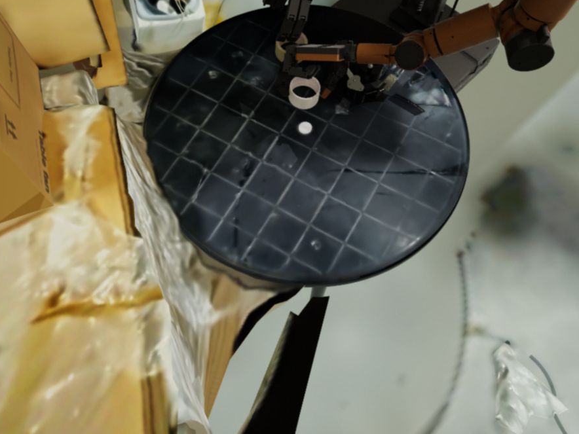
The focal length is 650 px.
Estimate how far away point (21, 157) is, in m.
1.295
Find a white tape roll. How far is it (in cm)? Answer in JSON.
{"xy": [304, 103], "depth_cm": 177.4}
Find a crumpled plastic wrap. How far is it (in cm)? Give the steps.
Position in the image: (531, 400)
Edges: (495, 410), (535, 376)
Apparent span = sqrt((535 - 495)^2 + (410 - 376)^2) = 52 px
Physical span: about 17.4 cm
Distance = focal length * physical span / apparent span = 650 * 17.4 / 52 = 217.5 cm
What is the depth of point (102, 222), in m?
1.407
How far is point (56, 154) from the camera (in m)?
1.470
